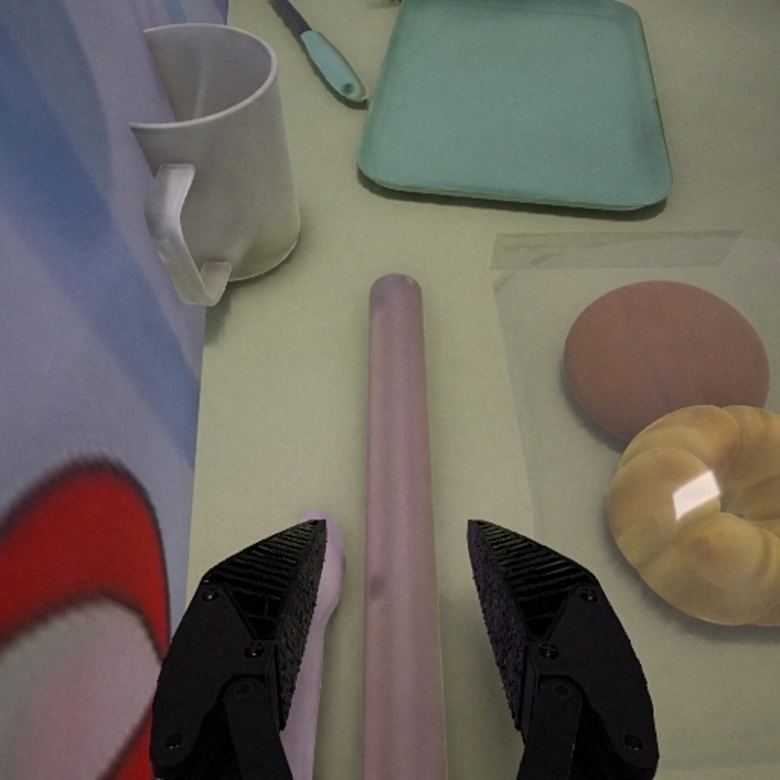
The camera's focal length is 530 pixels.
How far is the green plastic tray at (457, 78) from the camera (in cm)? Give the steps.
Physical size ~ 22.5 cm
Edges: (370, 105), (657, 105)
Size in the image = 657 - 370 = 287 px
Distance from the camera = focal length * physical size / size in the image = 530 * 22.5 / 287 = 41.6 cm
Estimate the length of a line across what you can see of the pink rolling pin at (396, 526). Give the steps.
Physical size ~ 2.9 cm
Edges: (364, 526), (434, 526)
Size in the image = 434 - 364 = 70 px
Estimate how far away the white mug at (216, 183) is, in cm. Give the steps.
Physical size ~ 13.9 cm
Edges: (194, 22), (230, 281)
Size in the image = sqrt((230 - 194)**2 + (281 - 22)**2) = 261 px
Distance from the camera = focal length * physical size / size in the image = 530 * 13.9 / 261 = 28.2 cm
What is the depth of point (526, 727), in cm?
12.4
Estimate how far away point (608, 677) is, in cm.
11.3
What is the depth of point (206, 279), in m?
0.299
